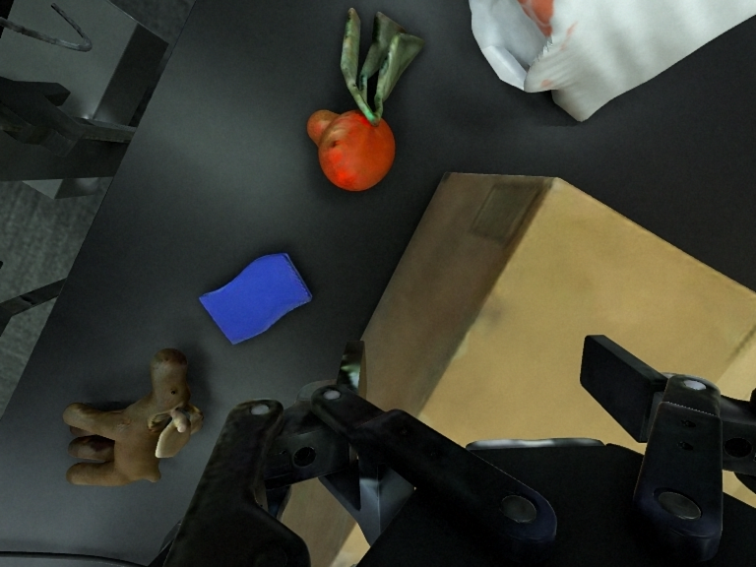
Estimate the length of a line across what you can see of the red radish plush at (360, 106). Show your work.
Real span ~ 17.6 cm
Edges: (335, 184), (390, 19)
Apparent span = sqrt((390 - 335)**2 + (184 - 19)**2) = 174 px
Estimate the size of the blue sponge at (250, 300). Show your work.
Real span ~ 11.7 cm
Edges: (216, 323), (297, 270)
Apparent span = sqrt((297 - 216)**2 + (323 - 270)**2) = 97 px
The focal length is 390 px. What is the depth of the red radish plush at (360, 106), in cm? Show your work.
Depth = focal length * real span / apparent span = 390 * 17.6 / 174 = 39.4 cm
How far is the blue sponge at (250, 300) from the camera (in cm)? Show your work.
Depth = focal length * real span / apparent span = 390 * 11.7 / 97 = 47.0 cm
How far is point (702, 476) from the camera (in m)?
0.071
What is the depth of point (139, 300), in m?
0.474
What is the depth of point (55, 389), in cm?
50.0
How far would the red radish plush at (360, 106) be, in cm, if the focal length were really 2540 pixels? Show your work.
Depth = focal length * real span / apparent span = 2540 * 17.6 / 174 = 256.9 cm
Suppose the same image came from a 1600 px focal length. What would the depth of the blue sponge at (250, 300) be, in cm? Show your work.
Depth = focal length * real span / apparent span = 1600 * 11.7 / 97 = 193.0 cm
